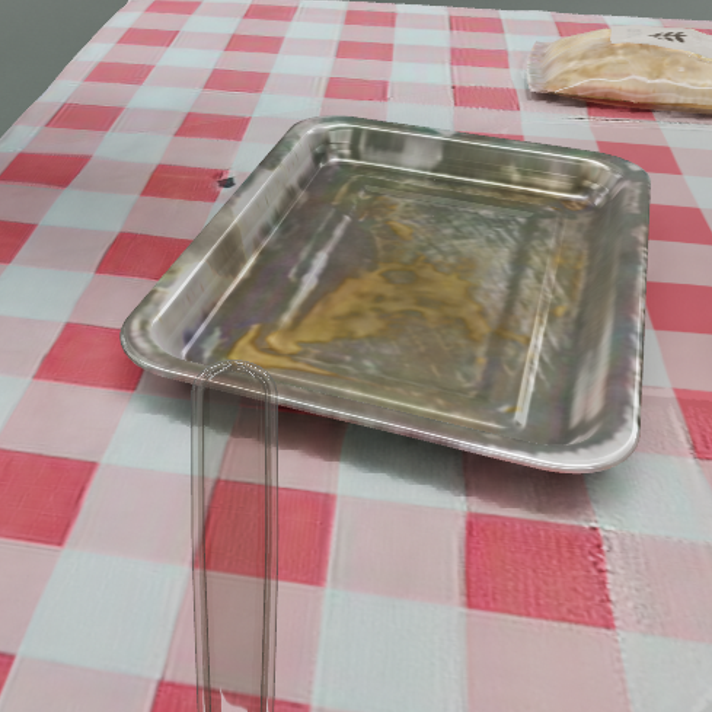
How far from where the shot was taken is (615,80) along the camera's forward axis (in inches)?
23.40

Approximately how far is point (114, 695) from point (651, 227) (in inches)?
14.07

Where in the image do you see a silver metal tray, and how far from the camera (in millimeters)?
[437, 360], 353 millimeters

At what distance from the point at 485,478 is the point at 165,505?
0.355 feet

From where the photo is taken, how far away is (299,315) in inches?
14.57

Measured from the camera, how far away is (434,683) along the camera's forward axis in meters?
0.231

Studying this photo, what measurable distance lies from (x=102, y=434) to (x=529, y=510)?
5.77 inches

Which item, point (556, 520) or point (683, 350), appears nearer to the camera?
point (556, 520)

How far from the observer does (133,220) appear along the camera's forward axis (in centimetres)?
42.9

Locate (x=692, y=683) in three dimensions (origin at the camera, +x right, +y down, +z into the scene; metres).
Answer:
(0.088, 0.089, 0.243)

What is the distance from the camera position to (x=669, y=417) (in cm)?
34.0

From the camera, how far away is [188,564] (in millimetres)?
254

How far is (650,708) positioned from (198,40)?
0.579m

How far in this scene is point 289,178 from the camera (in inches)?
18.00

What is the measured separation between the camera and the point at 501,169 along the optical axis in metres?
0.490

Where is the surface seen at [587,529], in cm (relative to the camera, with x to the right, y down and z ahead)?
(7.1, 5.6, 28.7)
